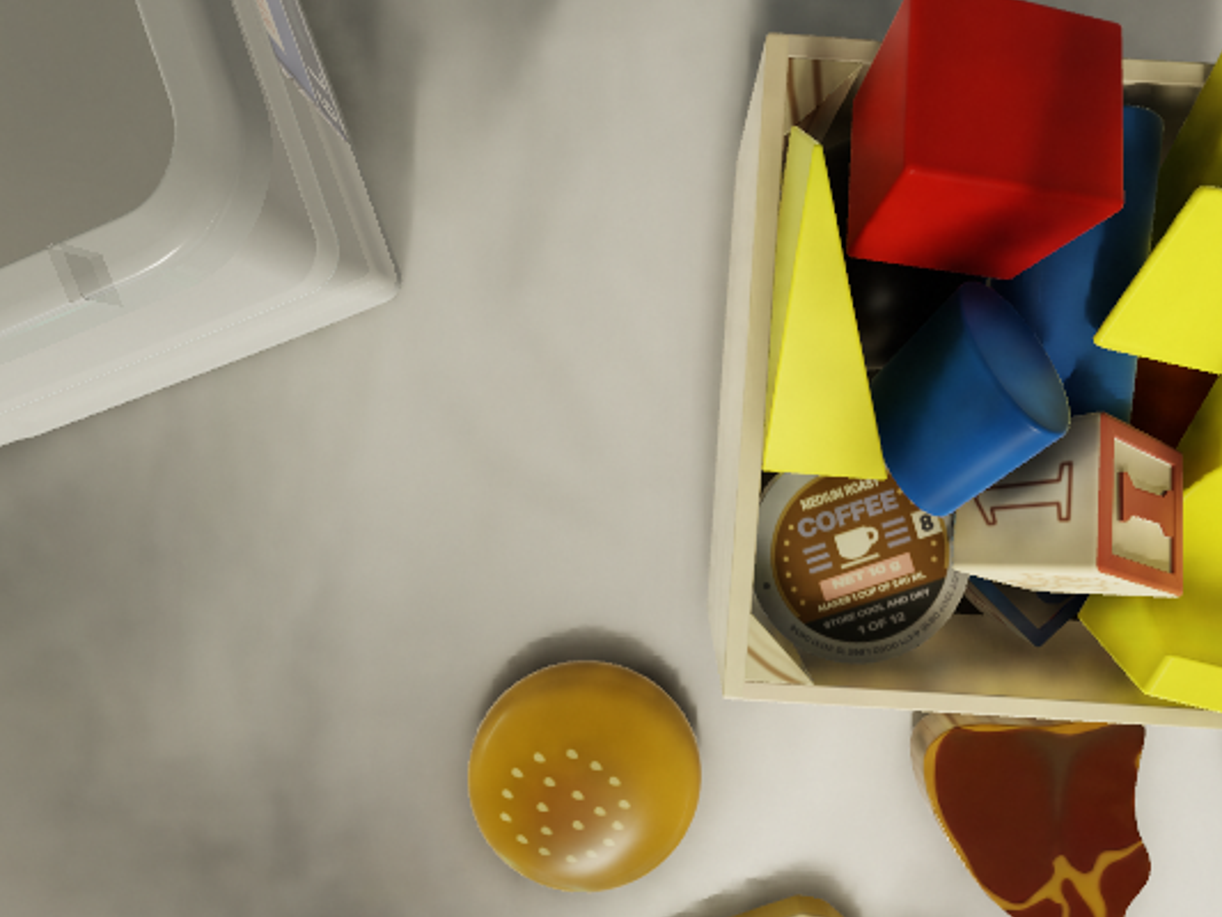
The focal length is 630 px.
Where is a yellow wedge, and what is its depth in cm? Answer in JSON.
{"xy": [805, 395], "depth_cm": 11.8}
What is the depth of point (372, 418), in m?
0.187
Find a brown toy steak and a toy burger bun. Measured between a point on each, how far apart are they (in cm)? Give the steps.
Brown toy steak: at (1071, 819), depth ≈ 18.5 cm
Toy burger bun: at (606, 787), depth ≈ 18.0 cm
Gap in the image plane ≈ 13.7 cm
Depth gap = 18.5 − 18.0 = 0.5 cm
Distance = √(gap in the image plane² + depth gap²) = √(13.7² + 0.5²) = 13.7 cm
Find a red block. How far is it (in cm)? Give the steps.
Position in the image: (989, 189)
Edges: (853, 113), (1123, 152)
Size in the image = √((1123 − 853)² + (152 − 113)²) = 273 px
Real size ≈ 4.6 cm
Distance = focal length × real size / size in the image = 630 × 4.6 / 273 = 10.6 cm
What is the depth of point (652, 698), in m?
0.185
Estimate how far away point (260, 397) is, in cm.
18.7
